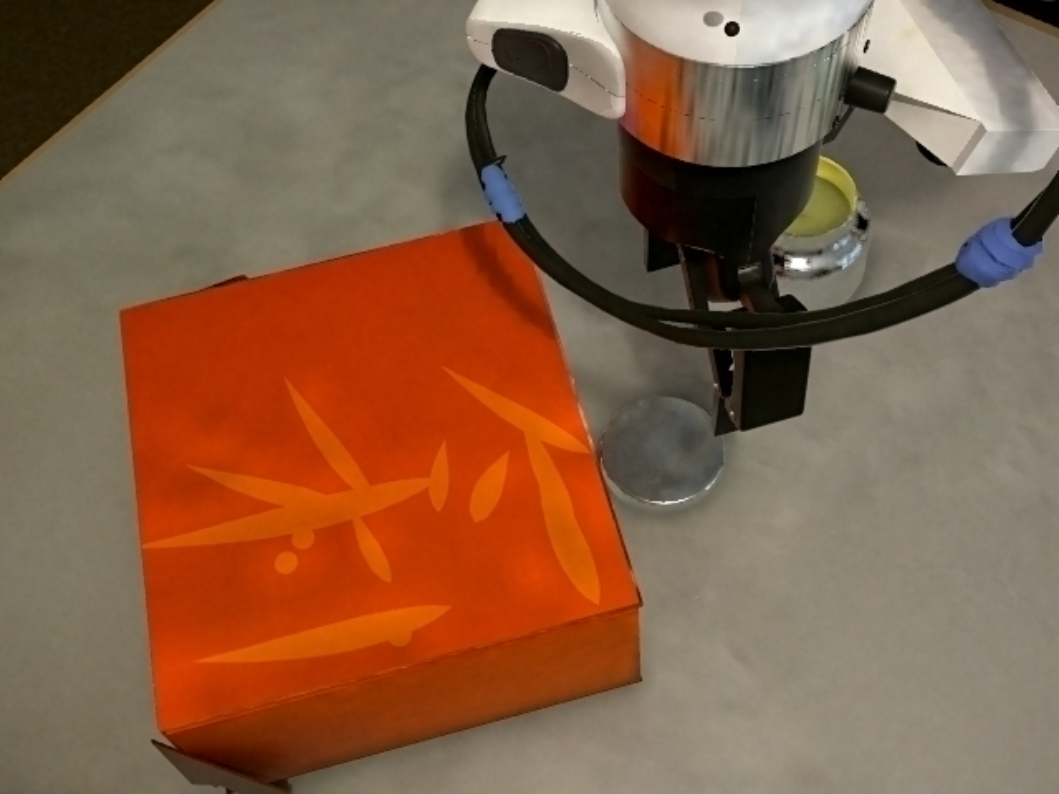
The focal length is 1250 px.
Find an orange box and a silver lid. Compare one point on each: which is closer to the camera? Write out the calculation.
Orange box: at (338, 616), depth ≈ 51.3 cm
Silver lid: at (661, 470), depth ≈ 63.7 cm
Compare the depths: 51.3 < 63.7
Closer to the camera: orange box
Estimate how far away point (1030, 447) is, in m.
0.644
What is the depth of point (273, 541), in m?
0.532
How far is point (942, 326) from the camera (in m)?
0.685
